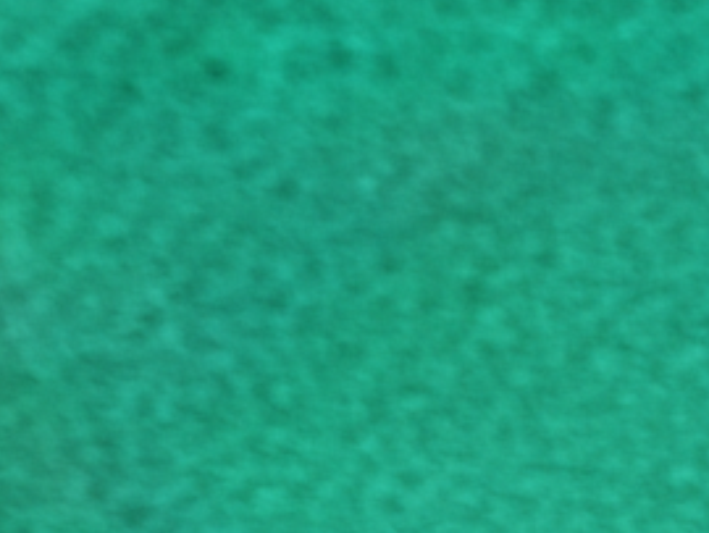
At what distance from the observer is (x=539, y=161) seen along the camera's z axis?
0.244ft

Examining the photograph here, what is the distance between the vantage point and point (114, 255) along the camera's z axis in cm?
7.6

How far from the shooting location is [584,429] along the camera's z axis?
0.260 ft

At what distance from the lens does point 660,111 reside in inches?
2.90

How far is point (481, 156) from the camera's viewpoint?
7.4cm

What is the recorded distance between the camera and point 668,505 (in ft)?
0.265

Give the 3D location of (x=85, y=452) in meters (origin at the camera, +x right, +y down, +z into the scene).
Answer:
(-0.014, 0.009, 0.079)

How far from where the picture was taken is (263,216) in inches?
2.96

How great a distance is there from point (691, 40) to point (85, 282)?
31 mm

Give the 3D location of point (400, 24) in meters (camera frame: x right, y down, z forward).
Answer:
(0.002, -0.011, 0.072)

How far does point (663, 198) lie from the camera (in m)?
0.075

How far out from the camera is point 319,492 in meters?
0.080

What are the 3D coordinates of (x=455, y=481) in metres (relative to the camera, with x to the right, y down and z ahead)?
(0.005, 0.011, 0.080)
